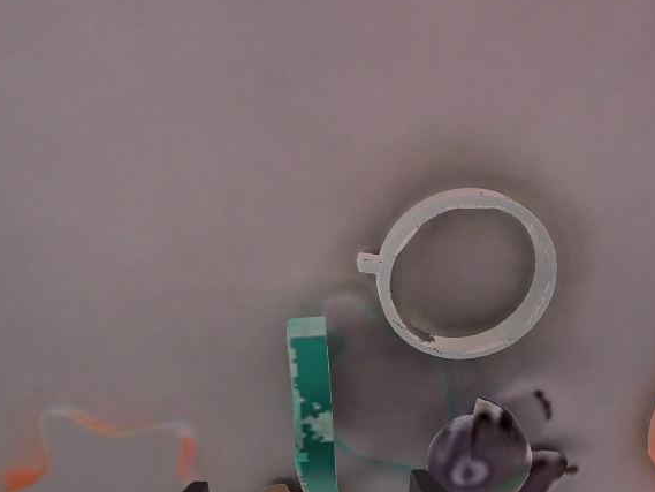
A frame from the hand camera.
(1) I need to know: is the white ring located at (542, 288) over 30 cm from the camera? Return JSON.
Solution: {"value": false}
(2) Estimate, in the real 3D scene, the distance from pixel (318, 475) to the white ring located at (542, 288). (Unit: centimeters) Return JSON.
Solution: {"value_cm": 6.8}
(3) Figure out whether pixel (528, 308) or pixel (318, 475) is nearer the camera. Return JSON.
Solution: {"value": "pixel (318, 475)"}
(4) What's the as-the-crow-flies distance from pixel (484, 408) to pixel (390, 265), in centimeters? Return JSON.
Solution: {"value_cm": 4.1}
(5) What's the depth to pixel (499, 439), in centimeters? Return JSON.
Solution: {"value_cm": 13.0}
(6) Kindly provide the distance between pixel (432, 471) and pixel (499, 439). (Unit: centimeters) Return JSON.
Solution: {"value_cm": 1.9}
(7) Let me check the distance from pixel (495, 446) to pixel (528, 308). (Unit: centimeters) Return JSON.
Solution: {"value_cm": 3.4}
(8) What's the camera's distance to pixel (390, 265), in centimeters? Return JSON.
Solution: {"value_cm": 13.1}
